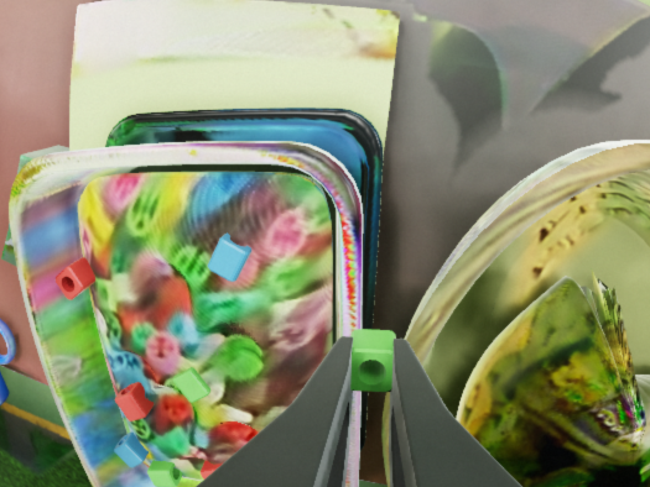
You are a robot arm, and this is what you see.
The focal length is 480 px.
i need the depth for the light blue block @ (227, 267) -> The estimated depth of the light blue block @ (227, 267) from the camera is 15.4 centimeters.
Please give distance of the light green block @ (188, 388) from the light blue block @ (227, 267). -> The distance from the light green block @ (188, 388) to the light blue block @ (227, 267) is 5.3 centimeters.
how far between the red block @ (71, 279) and pixel (119, 228) -> The direct distance between the red block @ (71, 279) and pixel (119, 228) works out to 3.2 centimeters.
Depth of the red block @ (71, 279) from the viewer? -> The distance from the camera to the red block @ (71, 279) is 17.1 centimeters.
Give me the range from the camera to the light green block @ (188, 388). -> Looking through the camera, the light green block @ (188, 388) is about 17.2 centimeters away.
Quick one: pixel (268, 157) or pixel (565, 272), which is farther out from the camera? -> Between pixel (565, 272) and pixel (268, 157), the more distant from the lens is pixel (565, 272).
From where this photo was taken, how far away is pixel (176, 445)? -> Seen from the camera, pixel (176, 445) lies at a depth of 18.8 centimeters.
How far is pixel (119, 228) from where the picture was taken? -> Looking through the camera, pixel (119, 228) is about 16.4 centimeters away.
